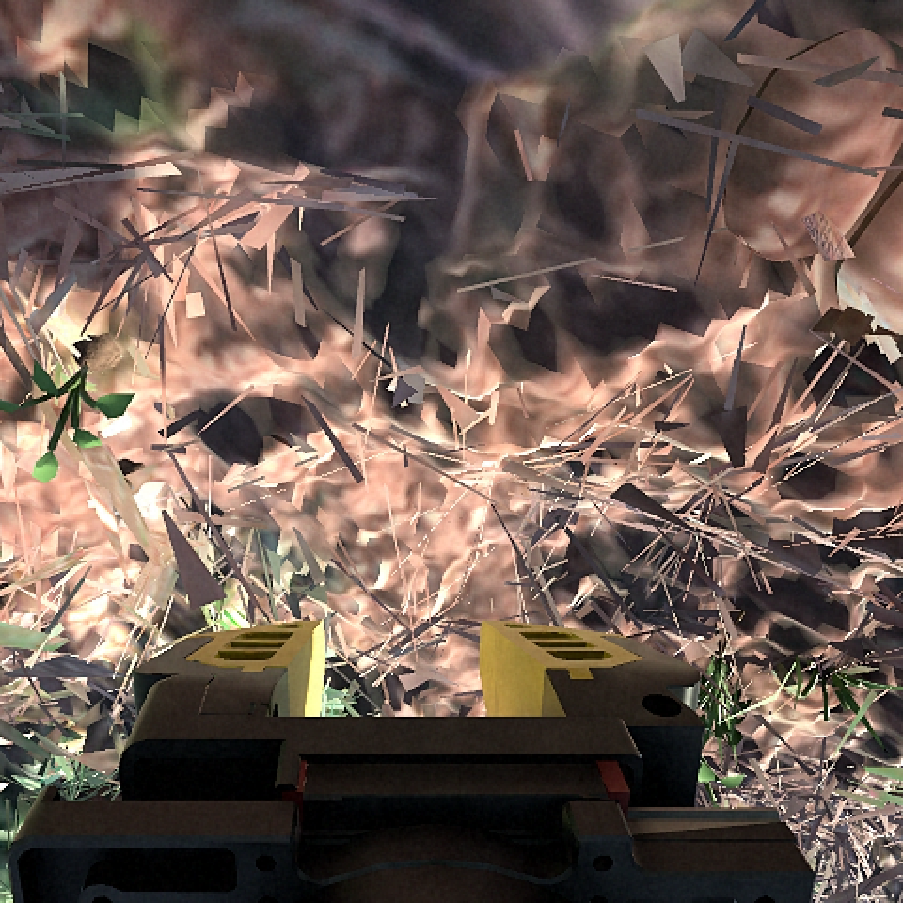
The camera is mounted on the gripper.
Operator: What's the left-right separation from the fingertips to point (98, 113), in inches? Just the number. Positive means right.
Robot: -2.5
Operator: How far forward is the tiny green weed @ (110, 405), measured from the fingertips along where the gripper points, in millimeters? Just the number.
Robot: 14
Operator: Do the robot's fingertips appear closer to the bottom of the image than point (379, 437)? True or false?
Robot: True
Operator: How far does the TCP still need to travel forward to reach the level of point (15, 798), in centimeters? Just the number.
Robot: 11.0
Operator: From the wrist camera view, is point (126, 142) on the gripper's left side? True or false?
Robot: True
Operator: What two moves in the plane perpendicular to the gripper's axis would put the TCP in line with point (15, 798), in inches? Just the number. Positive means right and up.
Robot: (-6.1, -5.4)
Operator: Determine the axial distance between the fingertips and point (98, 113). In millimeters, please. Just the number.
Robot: 5
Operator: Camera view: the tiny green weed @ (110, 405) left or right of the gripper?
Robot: left
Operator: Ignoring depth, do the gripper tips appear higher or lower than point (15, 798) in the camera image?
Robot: Higher
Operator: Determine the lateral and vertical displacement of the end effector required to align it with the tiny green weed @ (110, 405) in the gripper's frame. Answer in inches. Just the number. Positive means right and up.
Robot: (-2.7, 2.2)
